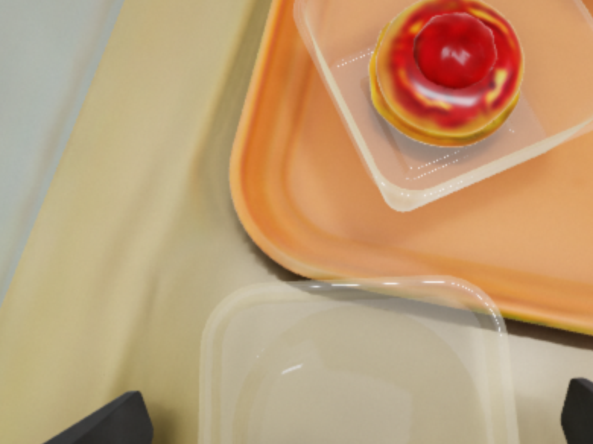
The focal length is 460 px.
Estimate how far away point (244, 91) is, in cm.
15.1
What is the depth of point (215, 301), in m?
0.14
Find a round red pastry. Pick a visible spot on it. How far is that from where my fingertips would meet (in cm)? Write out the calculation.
Where the fingertips would meet: pixel (354, 405), depth ≈ 10.9 cm
Round red pastry: pixel (475, 55), depth ≈ 12.0 cm
Forward = object depth − fingertip depth = 12.0 − 10.9 = 1.1 cm
Right of the fingertips ≈ 3.2 cm
Down from the fingertips ≈ -8.8 cm
Straight-line distance = √(forward² + right² + down²) = √(1.1² + 3.2² + (-8.8)²) = 9.4 cm
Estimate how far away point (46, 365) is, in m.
0.14
